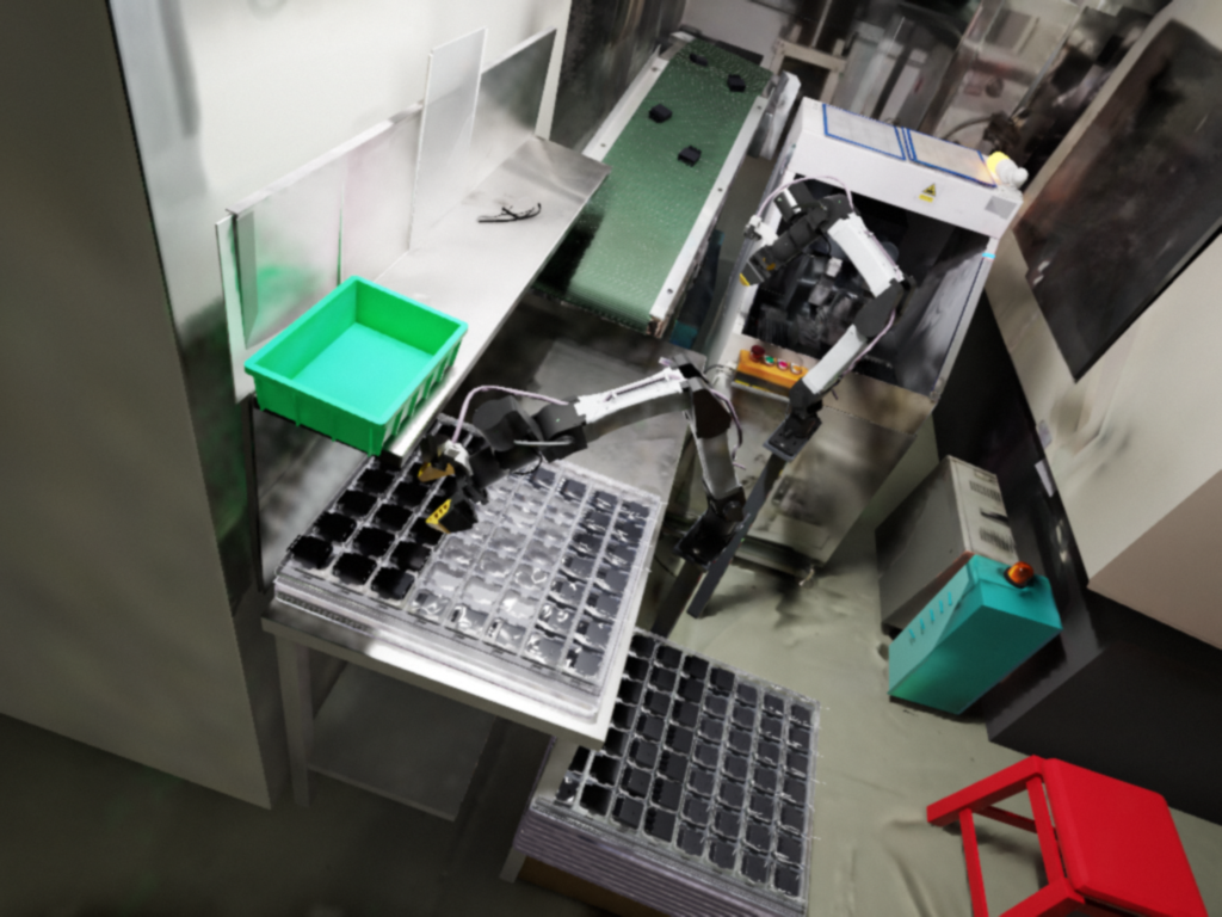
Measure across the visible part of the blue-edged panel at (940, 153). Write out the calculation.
Actual span ≈ 23.9 cm
Edge pixels: (904, 142), (989, 170)
Span in pixels = √((989 − 904)² + (170 − 142)²) = 89 px
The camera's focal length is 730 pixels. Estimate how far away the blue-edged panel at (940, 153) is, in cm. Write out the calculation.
Distance = focal length × actual span ÷ span in pixels = 730 × 23.9 ÷ 89 = 196.0 cm
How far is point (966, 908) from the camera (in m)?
1.89
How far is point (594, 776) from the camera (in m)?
1.42
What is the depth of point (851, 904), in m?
1.83
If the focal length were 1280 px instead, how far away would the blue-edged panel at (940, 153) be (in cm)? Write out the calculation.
Distance = focal length × actual span ÷ span in pixels = 1280 × 23.9 ÷ 89 = 343.7 cm
